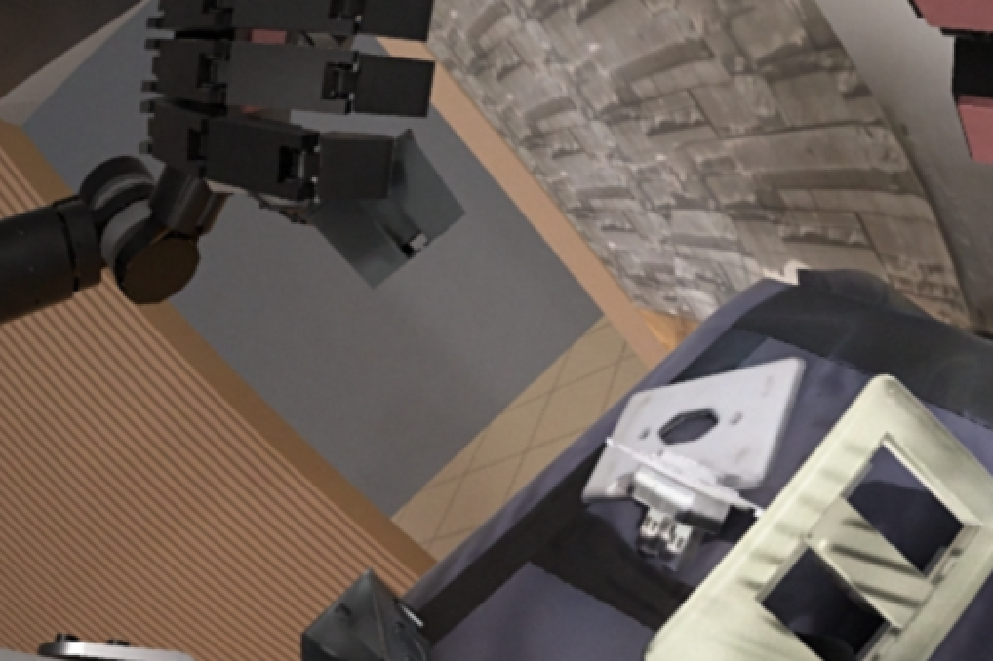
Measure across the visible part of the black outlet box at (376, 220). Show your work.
Real size ~ 5.6 cm
Opposite edges: (339, 251), (436, 171)
Size in pixels = sqrt((436 - 339)**2 + (251 - 171)**2) = 126 px
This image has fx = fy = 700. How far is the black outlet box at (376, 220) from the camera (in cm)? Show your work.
Distance from the camera = focal length * real size / size in pixels = 700 * 5.6 / 126 = 31.1 cm
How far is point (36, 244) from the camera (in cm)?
54.9
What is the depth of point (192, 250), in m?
0.676
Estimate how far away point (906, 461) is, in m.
0.204
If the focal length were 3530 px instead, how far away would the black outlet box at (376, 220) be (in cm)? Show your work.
Distance from the camera = focal length * real size / size in pixels = 3530 * 5.6 / 126 = 156.9 cm
